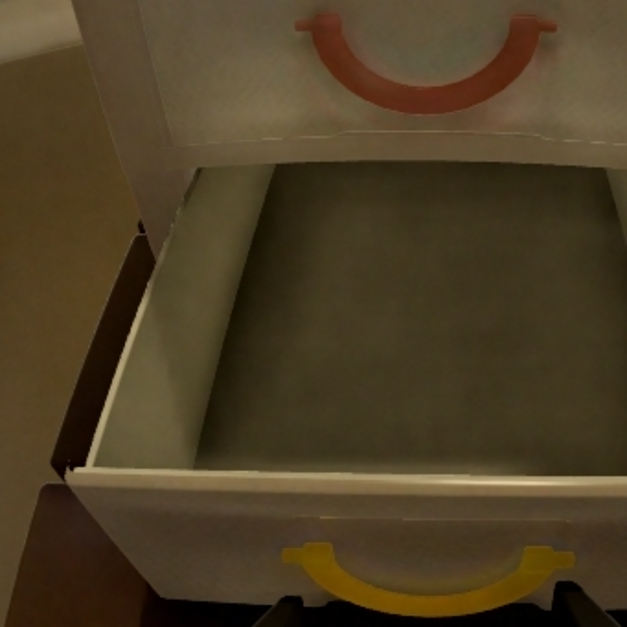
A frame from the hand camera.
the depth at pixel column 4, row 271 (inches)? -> 30.3 inches.
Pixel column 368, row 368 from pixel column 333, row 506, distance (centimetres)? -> 6.6 centimetres.
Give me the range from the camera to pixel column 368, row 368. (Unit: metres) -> 0.155 metres.
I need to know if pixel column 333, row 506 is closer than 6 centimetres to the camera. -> No.
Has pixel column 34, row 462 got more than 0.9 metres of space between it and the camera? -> No.
